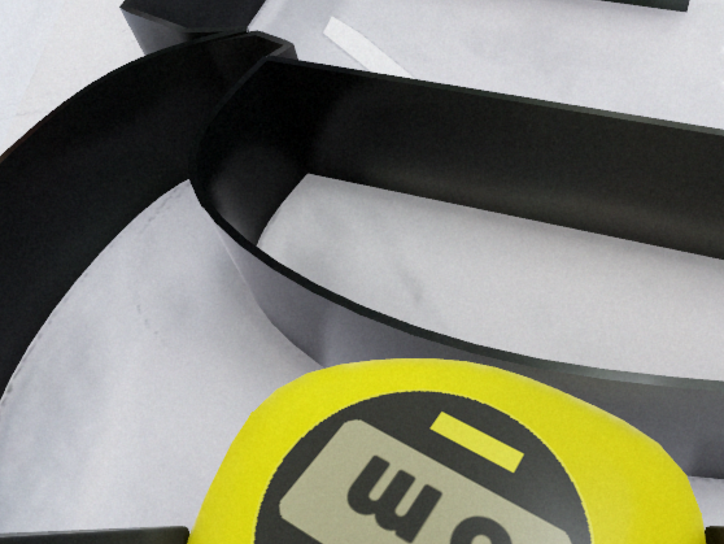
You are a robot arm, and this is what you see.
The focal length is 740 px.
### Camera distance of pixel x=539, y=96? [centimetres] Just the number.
23.6

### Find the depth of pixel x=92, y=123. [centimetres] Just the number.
20.7

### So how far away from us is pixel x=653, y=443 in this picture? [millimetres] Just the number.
105

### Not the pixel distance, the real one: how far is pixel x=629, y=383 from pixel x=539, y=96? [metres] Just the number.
0.129

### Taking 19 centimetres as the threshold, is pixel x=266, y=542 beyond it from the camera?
No.

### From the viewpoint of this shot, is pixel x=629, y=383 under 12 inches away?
Yes.

